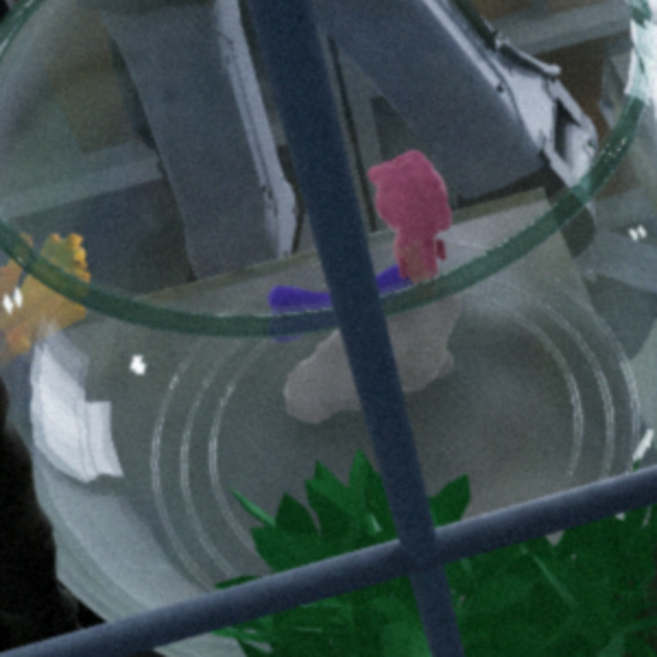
Does the camera see the spot at (284, 5) at a greater distance than the ornament near (413, 201)? Write 1 for yes and 0 for no.
Answer: 0
I'd like the distance from the camera to the spot at (496, 516). Give it in cm. Leave out the unit.
Answer: 7.4
the spot at (627, 548) vs the spot at (359, 586), which is further away
Answer: spot at (627, 548)
Tell me the distance from the viewpoint to the spot at (269, 634). Give it in cm. Leave out the unit.
Answer: 23.1
